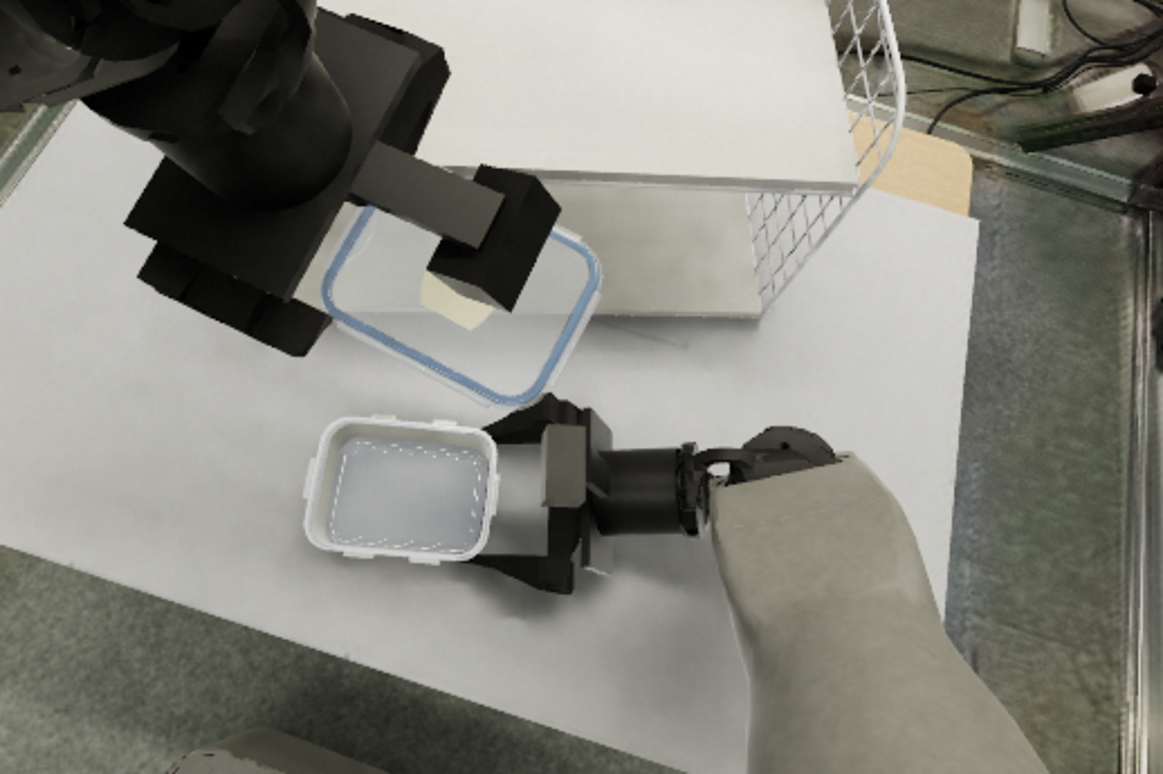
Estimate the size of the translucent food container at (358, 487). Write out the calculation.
Physical span ≈ 13.0 cm
Opposite edges: (305, 479), (498, 497)
Apparent span = √((498 − 305)² + (497 − 479)²) = 194 px
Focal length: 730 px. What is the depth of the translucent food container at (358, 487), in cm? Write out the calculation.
Distance from the camera = focal length × physical span / apparent span = 730 × 13.0 / 194 = 48.9 cm
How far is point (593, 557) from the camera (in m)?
0.46
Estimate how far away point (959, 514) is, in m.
1.22
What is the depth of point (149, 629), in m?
1.06
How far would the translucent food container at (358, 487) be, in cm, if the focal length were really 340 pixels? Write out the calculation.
Distance from the camera = focal length × physical span / apparent span = 340 × 13.0 / 194 = 22.8 cm
